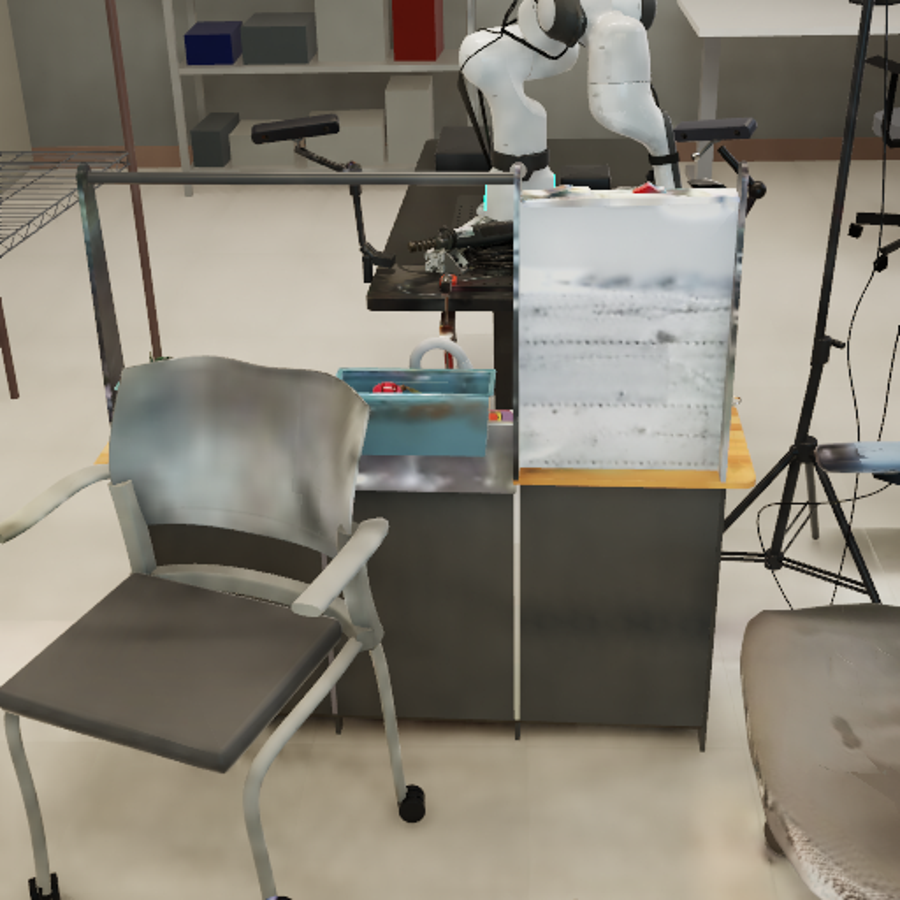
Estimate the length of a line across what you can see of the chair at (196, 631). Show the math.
Physical size ≈ 51.0 cm
Opposite edges: (38, 653), (373, 607)
Size in the image = sqrt((373 - 38)^2 + (653 - 607)^2) = 338 px
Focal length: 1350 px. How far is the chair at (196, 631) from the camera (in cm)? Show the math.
Depth = focal length * physical size / size in the image = 1350 * 51.0 / 338 = 203.7 cm
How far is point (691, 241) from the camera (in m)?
2.072
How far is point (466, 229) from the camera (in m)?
2.717
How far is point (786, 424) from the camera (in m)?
3.685
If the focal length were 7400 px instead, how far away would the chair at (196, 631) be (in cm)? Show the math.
Depth = focal length * physical size / size in the image = 7400 * 51.0 / 338 = 1116.6 cm
